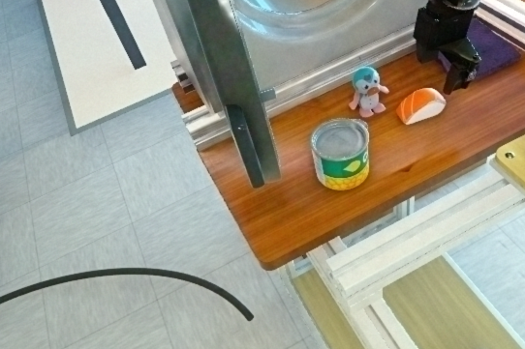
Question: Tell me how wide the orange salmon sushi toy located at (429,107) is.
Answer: 3.7 cm.

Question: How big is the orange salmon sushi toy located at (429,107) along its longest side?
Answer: 5.7 cm.

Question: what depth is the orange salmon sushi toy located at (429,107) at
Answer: 59.7 cm.

